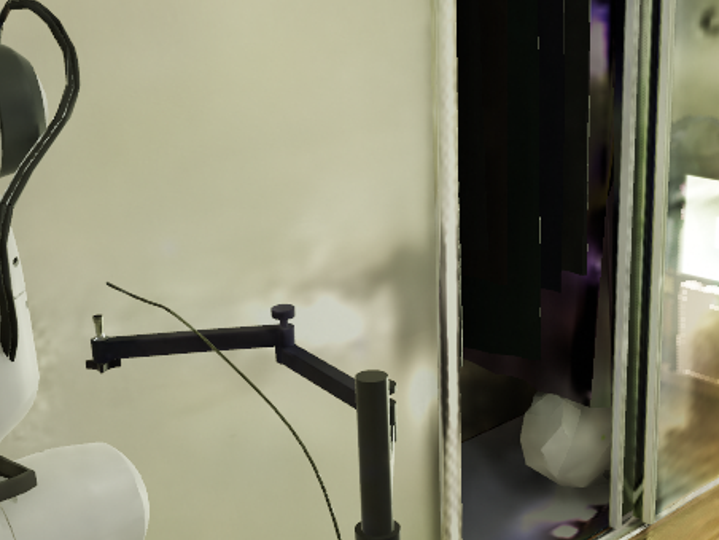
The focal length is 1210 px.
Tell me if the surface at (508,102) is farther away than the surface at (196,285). yes
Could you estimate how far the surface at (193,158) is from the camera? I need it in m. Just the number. 1.98
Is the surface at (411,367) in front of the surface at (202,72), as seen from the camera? no
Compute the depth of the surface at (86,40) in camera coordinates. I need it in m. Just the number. 1.81
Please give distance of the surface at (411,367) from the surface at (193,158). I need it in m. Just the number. 0.70
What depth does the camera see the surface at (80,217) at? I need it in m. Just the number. 1.86
